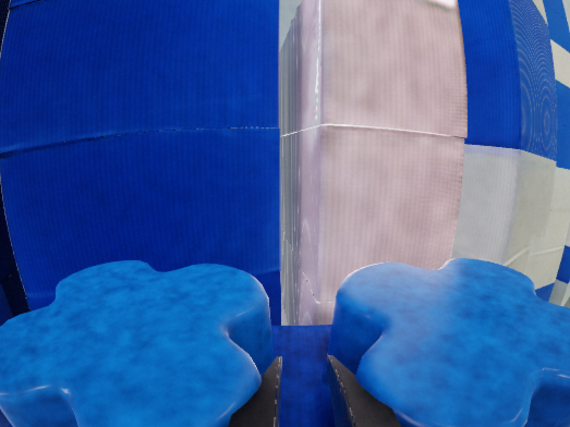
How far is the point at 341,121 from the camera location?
208mm

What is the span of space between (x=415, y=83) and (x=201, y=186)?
0.707 feet

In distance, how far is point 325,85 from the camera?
201 millimetres

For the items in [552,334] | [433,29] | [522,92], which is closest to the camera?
[552,334]

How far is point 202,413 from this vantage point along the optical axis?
0.185ft

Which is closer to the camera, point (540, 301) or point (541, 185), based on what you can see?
point (540, 301)

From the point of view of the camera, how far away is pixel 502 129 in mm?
272

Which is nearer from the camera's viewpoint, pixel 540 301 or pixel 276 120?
pixel 540 301

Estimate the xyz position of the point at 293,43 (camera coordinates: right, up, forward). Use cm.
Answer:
(1.0, 21.5, 31.2)

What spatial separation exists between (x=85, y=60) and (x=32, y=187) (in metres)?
0.129

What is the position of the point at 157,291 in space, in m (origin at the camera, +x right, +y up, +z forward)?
(-0.058, -0.035, 0.117)

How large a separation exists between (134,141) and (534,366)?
0.297 m

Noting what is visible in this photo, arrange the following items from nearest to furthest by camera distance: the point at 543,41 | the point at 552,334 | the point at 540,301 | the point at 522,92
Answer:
the point at 552,334 → the point at 540,301 → the point at 522,92 → the point at 543,41

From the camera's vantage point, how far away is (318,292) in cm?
24.4

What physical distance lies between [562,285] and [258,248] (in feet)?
4.221

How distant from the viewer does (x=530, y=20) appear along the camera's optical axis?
0.826 feet

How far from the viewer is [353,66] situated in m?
0.198

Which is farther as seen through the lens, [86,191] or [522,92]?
[522,92]

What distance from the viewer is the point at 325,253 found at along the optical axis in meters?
0.235

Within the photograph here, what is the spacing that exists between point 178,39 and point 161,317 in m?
0.239

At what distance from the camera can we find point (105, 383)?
0.197 feet

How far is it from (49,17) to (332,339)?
0.353m

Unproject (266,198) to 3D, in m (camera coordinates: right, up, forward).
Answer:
(-0.019, 0.015, 0.283)
